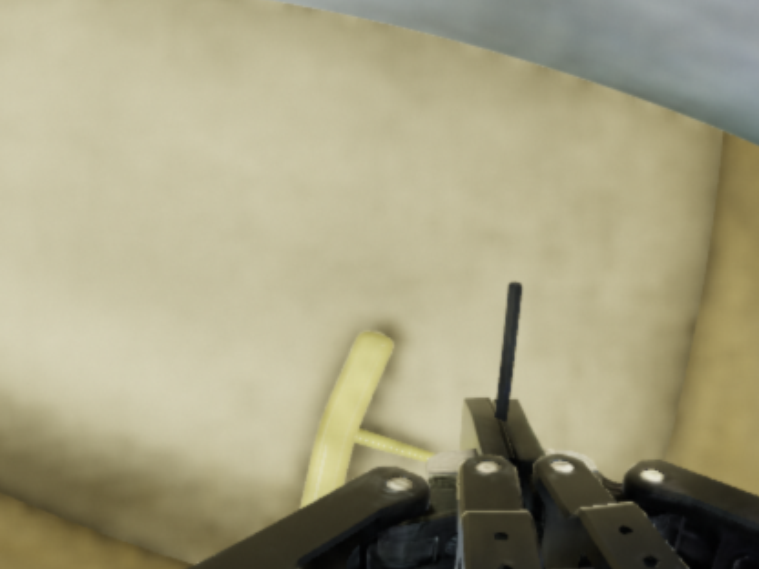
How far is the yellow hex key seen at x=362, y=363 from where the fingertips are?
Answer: 8 centimetres in a straight line.
